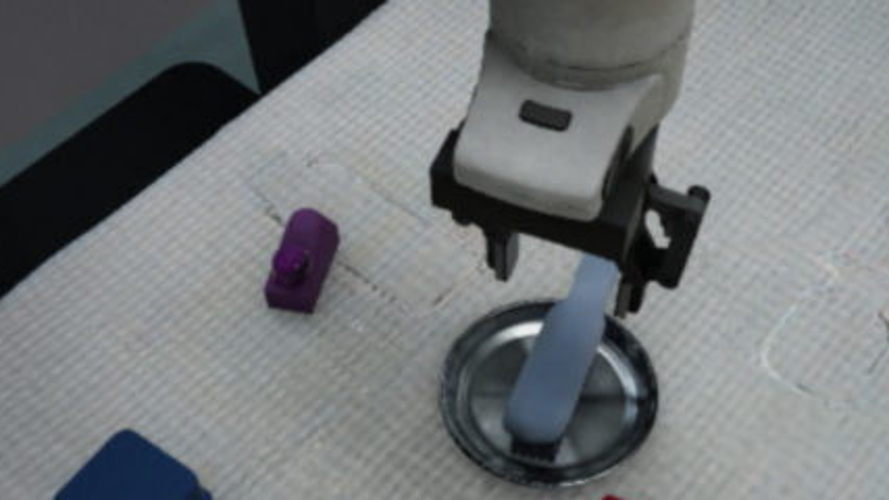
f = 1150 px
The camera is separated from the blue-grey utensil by 0.730 m.
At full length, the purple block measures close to 0.071 m.
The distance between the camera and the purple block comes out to 0.771 m.
